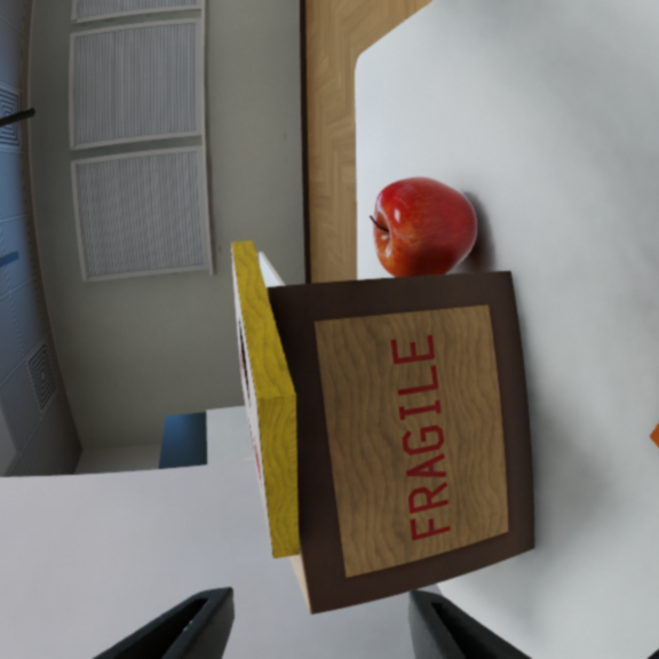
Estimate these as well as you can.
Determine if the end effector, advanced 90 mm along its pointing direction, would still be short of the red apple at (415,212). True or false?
True
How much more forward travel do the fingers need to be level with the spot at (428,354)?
167 mm
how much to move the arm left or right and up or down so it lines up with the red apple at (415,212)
Right by 59 mm / up by 175 mm
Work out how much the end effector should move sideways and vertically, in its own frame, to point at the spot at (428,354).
Right by 61 mm / up by 77 mm
